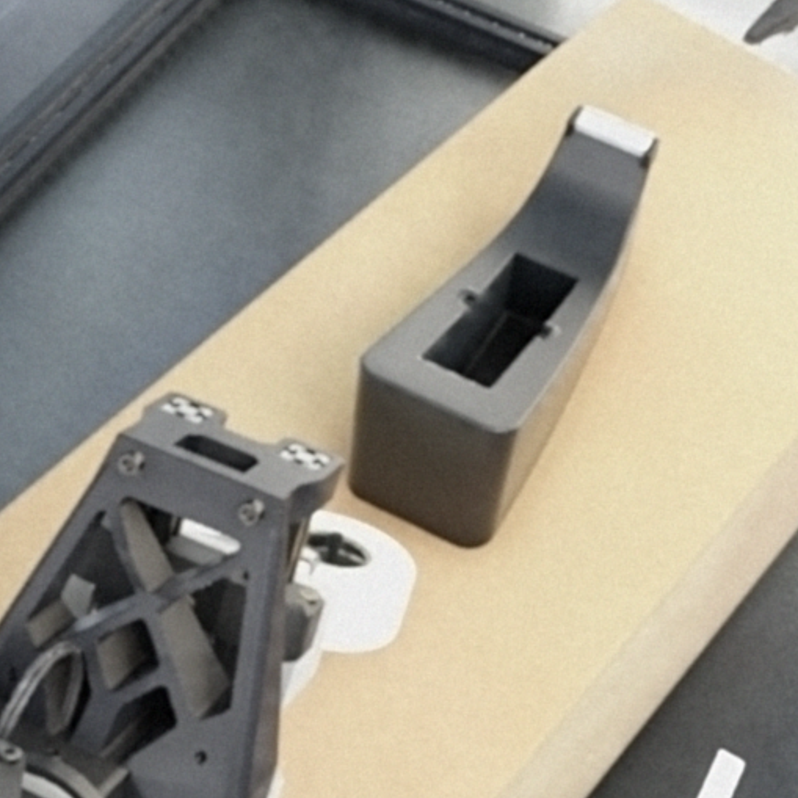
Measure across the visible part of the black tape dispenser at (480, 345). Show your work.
Physical size ≈ 16.2 cm
Endpoints: (395, 517), (598, 111)
Size in the image = √((598 - 395)² + (517 - 111)²) = 454 px
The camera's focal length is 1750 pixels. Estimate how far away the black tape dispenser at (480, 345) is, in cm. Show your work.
Distance = focal length · physical size / size in the image = 1750 · 16.2 / 454 = 62.4 cm
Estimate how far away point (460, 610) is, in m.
0.56
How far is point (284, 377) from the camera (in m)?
0.61
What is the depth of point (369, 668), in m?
0.54
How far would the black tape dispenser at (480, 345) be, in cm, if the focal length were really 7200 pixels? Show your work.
Distance = focal length · physical size / size in the image = 7200 · 16.2 / 454 = 256.9 cm
